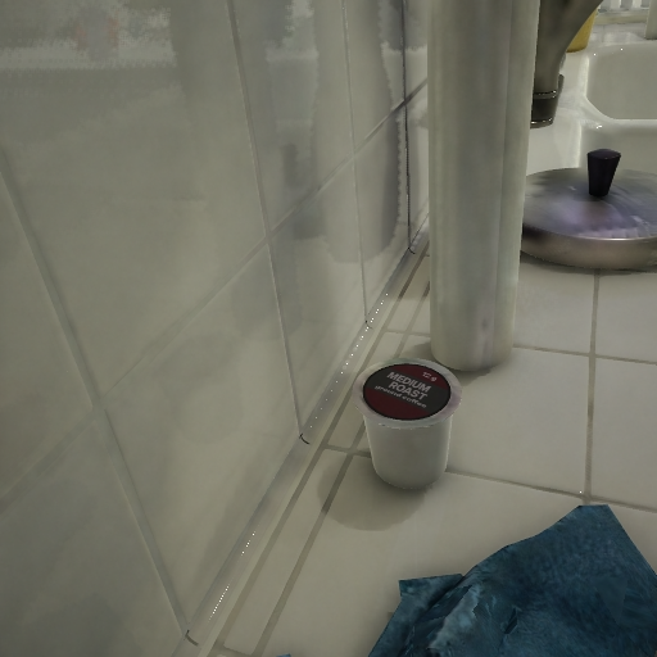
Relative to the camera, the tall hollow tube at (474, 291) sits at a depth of 0.33 metres.
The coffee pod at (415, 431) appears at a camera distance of 0.26 metres.
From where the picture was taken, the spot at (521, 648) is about 0.19 metres away.
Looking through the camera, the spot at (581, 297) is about 0.41 metres away.
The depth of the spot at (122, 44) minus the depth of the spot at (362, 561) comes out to -0.09 metres.
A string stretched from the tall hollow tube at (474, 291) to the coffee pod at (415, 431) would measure 0.10 metres.
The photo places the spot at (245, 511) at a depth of 0.27 metres.
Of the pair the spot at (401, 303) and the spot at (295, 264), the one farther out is the spot at (401, 303).
